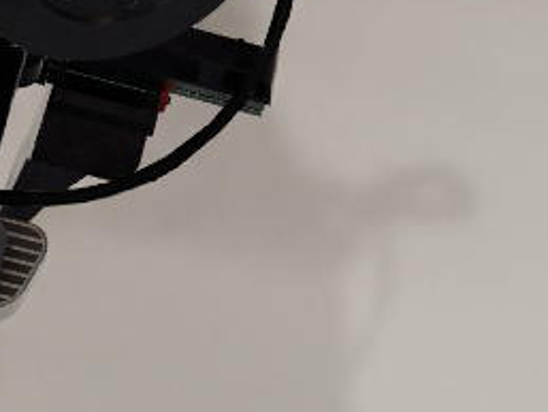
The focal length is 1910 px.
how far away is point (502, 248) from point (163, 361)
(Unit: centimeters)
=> Roughly 12.4 cm.
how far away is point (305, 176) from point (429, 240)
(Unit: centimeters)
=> Roughly 4.7 cm.
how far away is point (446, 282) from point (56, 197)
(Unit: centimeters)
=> Roughly 21.9 cm.
